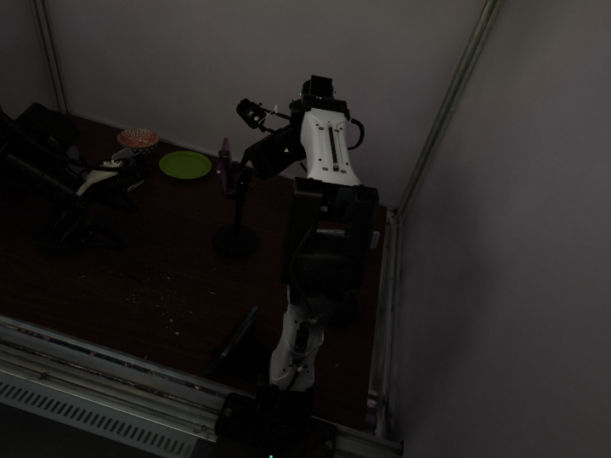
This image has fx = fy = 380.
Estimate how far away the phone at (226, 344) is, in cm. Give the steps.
True size ≈ 15.0 cm
Endpoints: (207, 373), (255, 305)
Size in pixels = √((255 − 207)² + (373 − 305)²) = 83 px
Depth = focal length × true size / size in pixels = 380 × 15.0 / 83 = 68.7 cm
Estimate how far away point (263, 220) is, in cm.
106.0
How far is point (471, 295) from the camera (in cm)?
57.0
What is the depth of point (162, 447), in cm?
59.3
